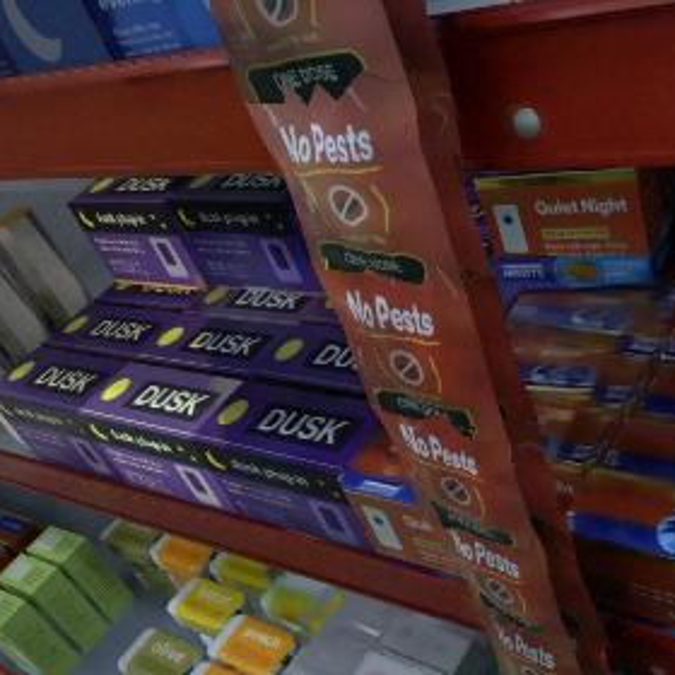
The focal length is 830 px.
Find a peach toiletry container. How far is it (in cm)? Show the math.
Position in the image: (273, 654)
Opposite edges: (241, 672), (267, 622)
Size in pixels = sqrt((267 - 241)^2 + (672 - 622)^2) = 56 px
True size ≈ 5.5 cm
Distance = focal length * true size / size in pixels = 830 * 5.5 / 56 = 81.5 cm
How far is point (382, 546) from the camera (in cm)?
52.0
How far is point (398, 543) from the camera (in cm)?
50.6
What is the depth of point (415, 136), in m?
0.235
